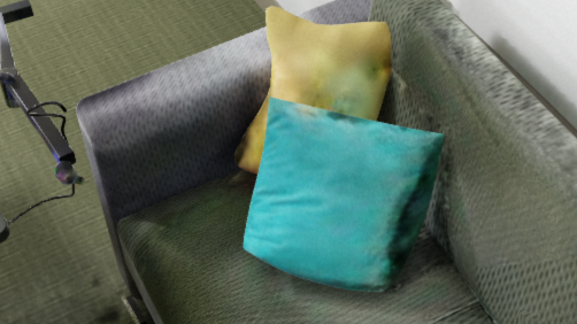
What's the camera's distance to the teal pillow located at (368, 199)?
~1.61 m
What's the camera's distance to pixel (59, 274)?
~2.25 m
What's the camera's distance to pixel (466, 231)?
~1.65 m
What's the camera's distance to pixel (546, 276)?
~1.48 m
